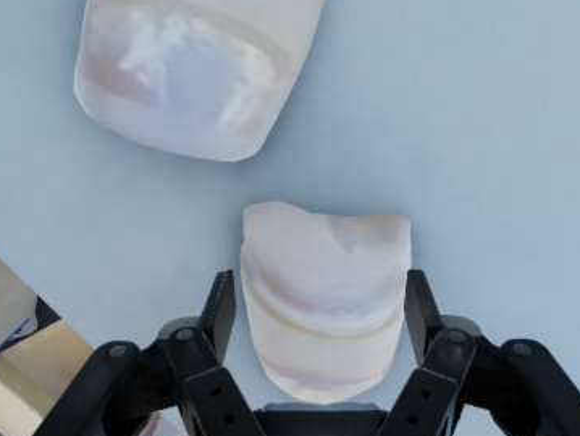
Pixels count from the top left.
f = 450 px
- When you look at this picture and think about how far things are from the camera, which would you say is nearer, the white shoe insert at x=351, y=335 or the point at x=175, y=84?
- It looks like the point at x=175, y=84 is nearer.
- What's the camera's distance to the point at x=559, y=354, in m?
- Approximately 0.225 metres.
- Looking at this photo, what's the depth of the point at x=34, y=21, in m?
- Around 0.175 metres.
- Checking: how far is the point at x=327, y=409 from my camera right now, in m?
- 0.118 metres from the camera.
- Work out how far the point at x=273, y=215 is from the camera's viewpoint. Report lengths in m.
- Around 0.195 metres.
